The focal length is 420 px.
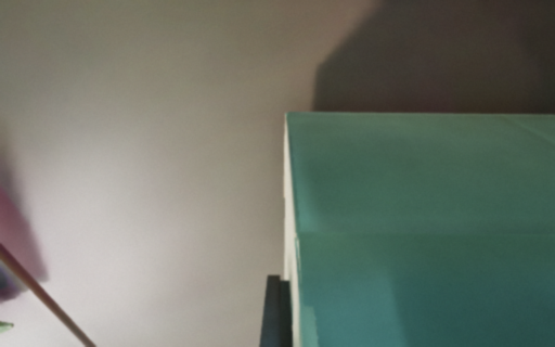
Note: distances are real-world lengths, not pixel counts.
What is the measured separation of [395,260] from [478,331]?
2.0cm

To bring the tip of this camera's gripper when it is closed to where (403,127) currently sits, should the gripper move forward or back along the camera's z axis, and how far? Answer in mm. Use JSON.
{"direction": "forward", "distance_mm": 40}

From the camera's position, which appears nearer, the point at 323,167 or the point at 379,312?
the point at 379,312

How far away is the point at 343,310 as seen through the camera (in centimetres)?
7.1

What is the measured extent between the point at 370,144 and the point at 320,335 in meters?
0.09

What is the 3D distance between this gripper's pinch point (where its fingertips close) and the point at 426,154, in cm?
6.2

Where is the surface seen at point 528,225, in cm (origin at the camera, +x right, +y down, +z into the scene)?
(5.7, 1.2, 9.4)

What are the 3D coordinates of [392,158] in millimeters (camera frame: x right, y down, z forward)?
(36, -5, 132)

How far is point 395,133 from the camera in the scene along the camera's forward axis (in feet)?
0.51

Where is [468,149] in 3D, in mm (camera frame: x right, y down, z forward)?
(65, -8, 141)

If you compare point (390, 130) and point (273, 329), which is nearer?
point (273, 329)

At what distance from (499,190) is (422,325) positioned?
0.06 m

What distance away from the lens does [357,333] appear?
6.7 cm

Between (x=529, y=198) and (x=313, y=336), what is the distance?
0.07 meters

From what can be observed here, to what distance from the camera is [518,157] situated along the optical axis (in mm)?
133

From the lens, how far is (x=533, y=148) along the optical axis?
143mm

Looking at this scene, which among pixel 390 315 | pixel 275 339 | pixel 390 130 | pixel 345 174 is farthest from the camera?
pixel 390 130

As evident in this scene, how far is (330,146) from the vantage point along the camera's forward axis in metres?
0.14

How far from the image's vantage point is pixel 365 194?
0.354 feet

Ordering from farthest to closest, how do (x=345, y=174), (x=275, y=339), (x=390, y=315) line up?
(x=345, y=174), (x=275, y=339), (x=390, y=315)

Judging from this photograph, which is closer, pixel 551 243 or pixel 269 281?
pixel 551 243

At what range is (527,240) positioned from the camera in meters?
0.09

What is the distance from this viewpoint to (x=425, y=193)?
109 mm

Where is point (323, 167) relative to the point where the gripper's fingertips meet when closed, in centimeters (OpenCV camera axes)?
(0.9, -3.9, 0.0)

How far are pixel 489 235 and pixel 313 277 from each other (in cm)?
4.1
